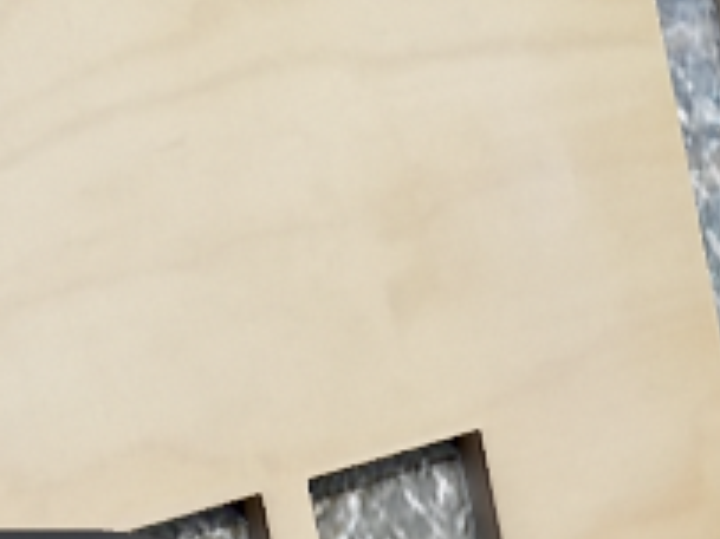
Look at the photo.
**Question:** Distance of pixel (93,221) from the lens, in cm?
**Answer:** 43.6

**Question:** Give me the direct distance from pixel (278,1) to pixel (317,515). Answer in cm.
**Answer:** 15.1

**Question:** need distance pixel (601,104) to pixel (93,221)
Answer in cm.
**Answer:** 17.8

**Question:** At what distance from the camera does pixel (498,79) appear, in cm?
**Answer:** 50.4

